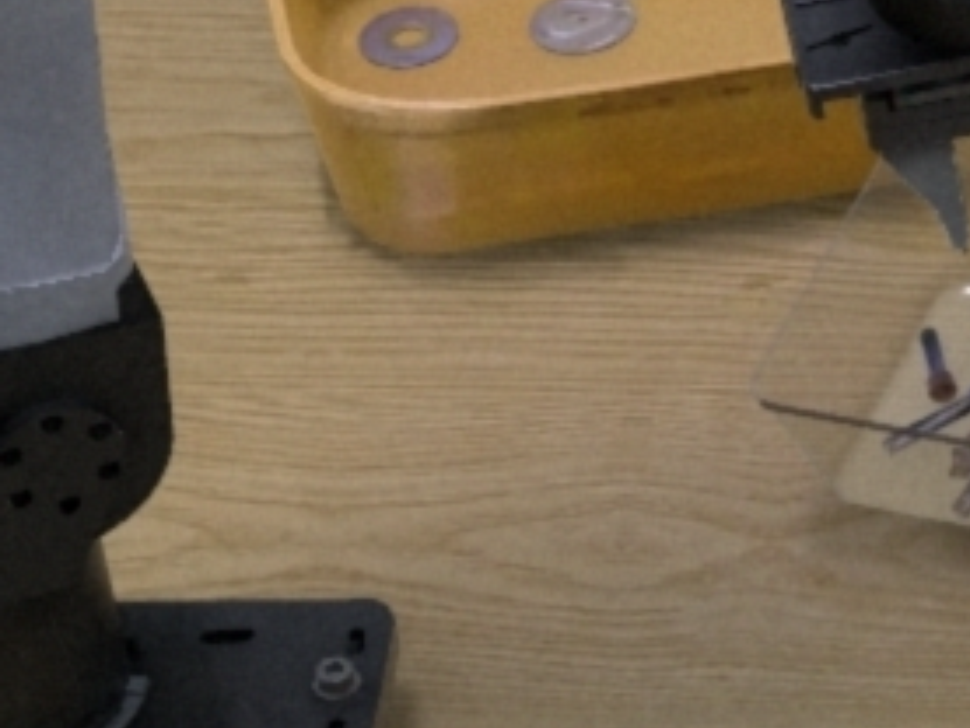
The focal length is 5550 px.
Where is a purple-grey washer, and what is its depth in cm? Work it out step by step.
Location: (432, 19)
Edge pixels: (357, 38), (458, 38)
Size in pixels = 458 - 357 = 101 px
Physical size ≈ 3.2 cm
Distance from the camera = focal length * physical size / size in pixels = 5550 * 3.2 / 101 = 175.8 cm
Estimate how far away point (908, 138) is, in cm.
148.6
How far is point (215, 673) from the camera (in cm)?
148.7
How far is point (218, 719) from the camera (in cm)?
147.2
